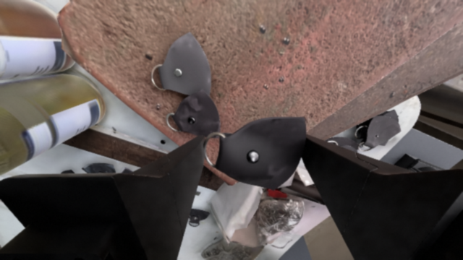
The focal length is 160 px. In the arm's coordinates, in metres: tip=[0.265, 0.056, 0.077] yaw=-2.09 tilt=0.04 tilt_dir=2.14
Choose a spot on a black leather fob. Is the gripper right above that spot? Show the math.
Black leather fob: at (201, 215)
Where the gripper would land: (243, 105)
Gap right in the picture ≈ -0.086 m
Gap up in the picture ≈ -0.276 m
Picture right, in the arm's axes = (cos(yaw), sin(yaw)) = (cos(-2.09), sin(-2.09)) = (-0.496, -0.868)
Picture up, in the arm's axes = (-sin(yaw), cos(yaw)) = (0.868, -0.496)
Move = gap right × picture right + gap up × picture up = -0.086 × (-0.496, -0.868) + (-0.276) × (0.868, -0.496) = (-0.197, 0.212) m
New position = tip + move = (0.265, 0.056) + (-0.197, 0.212) = (0.068, 0.268) m
Length of the move = √((-0.197)² + 0.212²) = 0.289 m
Lined up (within 0.02 m)? 0.289 ≥ 0.02, so no
